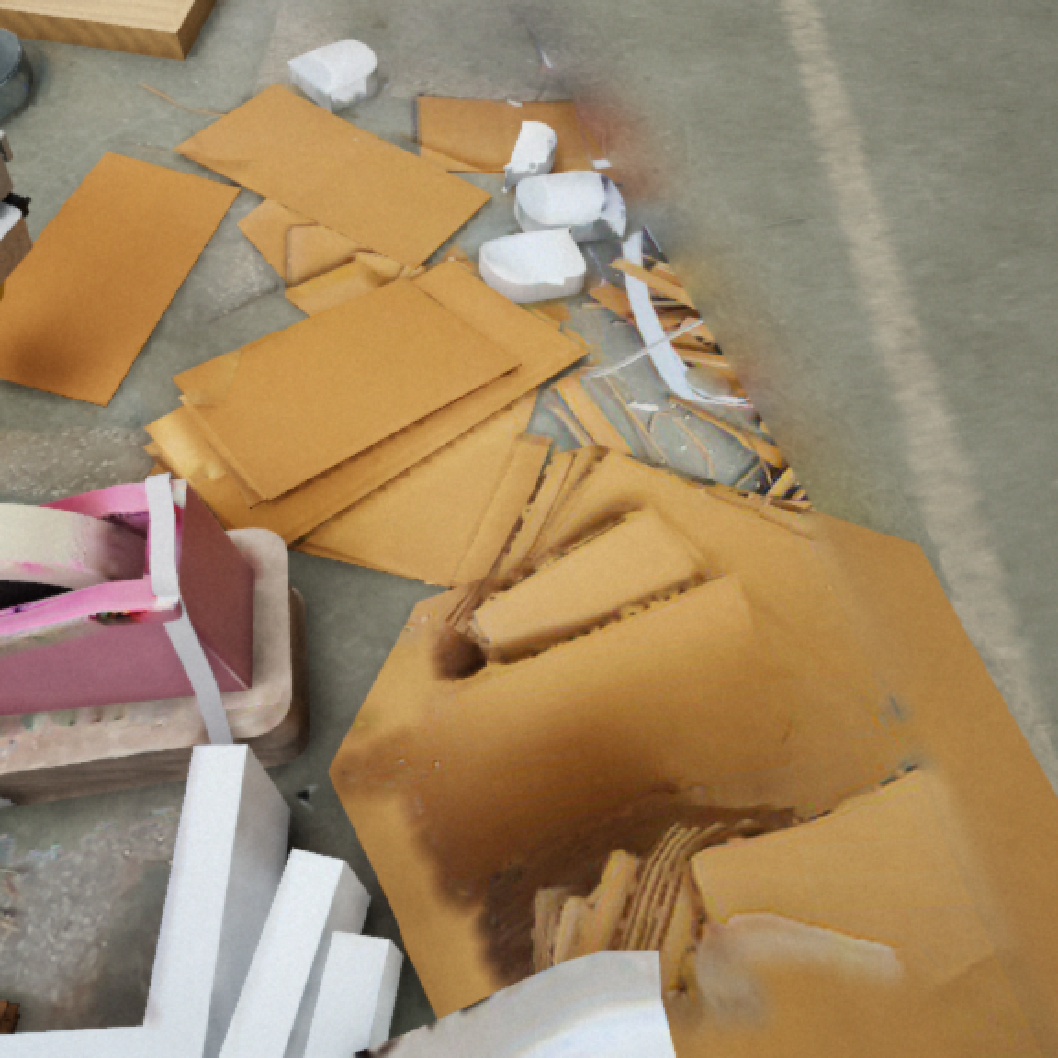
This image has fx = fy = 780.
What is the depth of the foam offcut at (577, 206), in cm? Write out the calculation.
True size ≈ 9.3 cm
Edges: (514, 206), (624, 206)
Apparent size = 624 - 514 = 110 px
Distance from the camera = focal length * true size / apparent size = 780 * 9.3 / 110 = 65.9 cm
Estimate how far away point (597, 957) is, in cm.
23.9
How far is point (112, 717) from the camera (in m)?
0.373
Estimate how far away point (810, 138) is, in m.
0.773
